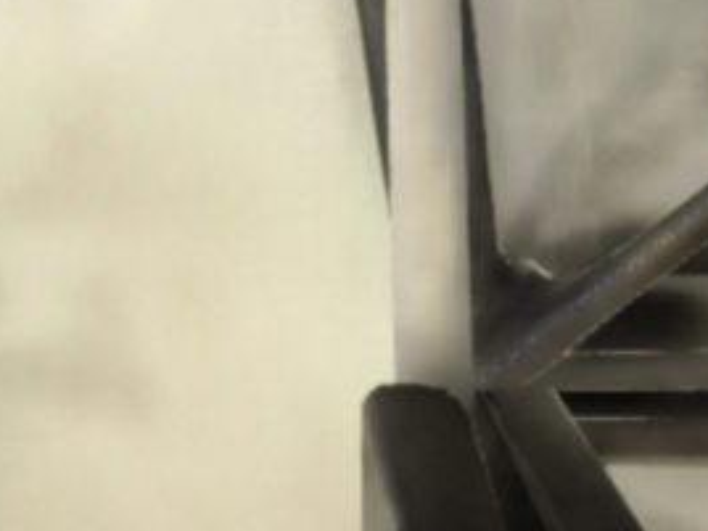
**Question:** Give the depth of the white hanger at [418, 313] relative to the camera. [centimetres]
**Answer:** Roughly 16.5 centimetres from the viewpoint.

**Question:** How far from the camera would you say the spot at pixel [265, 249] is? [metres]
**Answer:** 0.421 metres, roughly.

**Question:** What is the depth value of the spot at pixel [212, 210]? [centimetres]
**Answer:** Somewhere near 41.8 centimetres.

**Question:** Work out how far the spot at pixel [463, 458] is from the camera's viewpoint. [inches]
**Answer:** About 6.0 inches from the camera.

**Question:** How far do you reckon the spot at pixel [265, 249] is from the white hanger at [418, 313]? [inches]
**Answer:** It's about 10.1 inches.

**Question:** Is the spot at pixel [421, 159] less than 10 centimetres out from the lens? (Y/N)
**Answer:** N.

